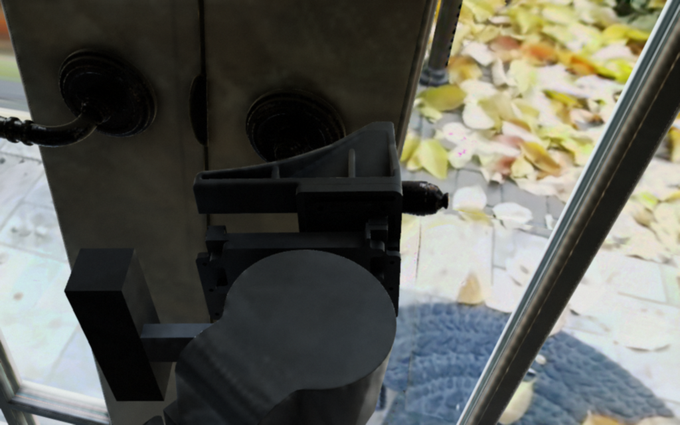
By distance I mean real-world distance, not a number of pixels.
Going straight from the spot at (210, 103) to the spot at (108, 172) covers 0.121 meters.
Measured from the camera, the spot at (191, 101) is 0.459 meters away.
In the real scene, the spot at (98, 45) and the spot at (191, 101) are separated by 0.069 meters, point to point.
The distance from the camera to the spot at (391, 288) is 0.350 meters.
In this image, the depth of the spot at (141, 77) is roughly 0.451 meters.
Relative to the camera, the spot at (52, 417) is deeper than the spot at (98, 45) by 0.417 meters.
The photo places the spot at (108, 172) at a depth of 0.527 meters.
The distance from the camera to the spot at (210, 103) is 0.461 meters.
